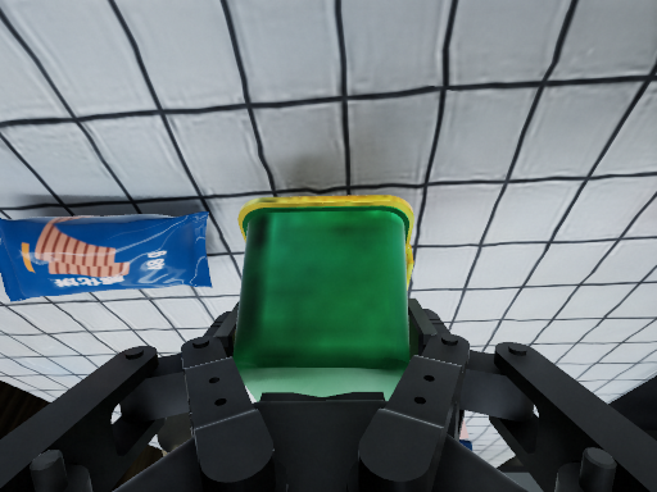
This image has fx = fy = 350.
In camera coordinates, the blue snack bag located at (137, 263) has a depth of 7 in.
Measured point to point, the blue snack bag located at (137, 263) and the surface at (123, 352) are 3 in apart.
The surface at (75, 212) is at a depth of 7 in.
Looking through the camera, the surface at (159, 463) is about 3 in away.
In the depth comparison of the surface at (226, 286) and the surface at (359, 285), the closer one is the surface at (359, 285).
